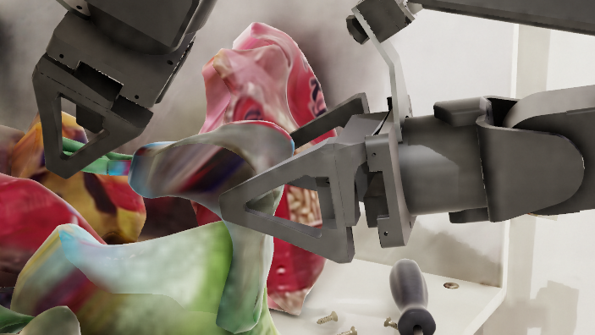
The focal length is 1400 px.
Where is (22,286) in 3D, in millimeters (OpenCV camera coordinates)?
(-172, 74, 873)

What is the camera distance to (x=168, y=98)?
1.154m

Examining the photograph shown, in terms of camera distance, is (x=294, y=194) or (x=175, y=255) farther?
(x=294, y=194)

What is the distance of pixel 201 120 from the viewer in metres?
1.145

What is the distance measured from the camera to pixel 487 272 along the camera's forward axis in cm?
107.1

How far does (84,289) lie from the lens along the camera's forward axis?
85.5 cm

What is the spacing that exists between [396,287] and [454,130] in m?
0.261

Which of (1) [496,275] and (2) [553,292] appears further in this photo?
(2) [553,292]

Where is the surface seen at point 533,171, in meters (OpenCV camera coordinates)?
(0.127, 0.002, 0.755)

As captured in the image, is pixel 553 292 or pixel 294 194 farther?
pixel 553 292

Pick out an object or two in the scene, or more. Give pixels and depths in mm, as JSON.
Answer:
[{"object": "dark handled screwdriver", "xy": [404, 297], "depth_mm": 993}]

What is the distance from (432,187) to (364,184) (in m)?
0.091

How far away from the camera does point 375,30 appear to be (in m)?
0.776

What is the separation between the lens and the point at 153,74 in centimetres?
75.1

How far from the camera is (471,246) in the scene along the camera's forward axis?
1.071m

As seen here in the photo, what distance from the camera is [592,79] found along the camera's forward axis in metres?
1.226

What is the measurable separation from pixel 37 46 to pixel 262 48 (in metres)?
0.271

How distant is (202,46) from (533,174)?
1.436 ft
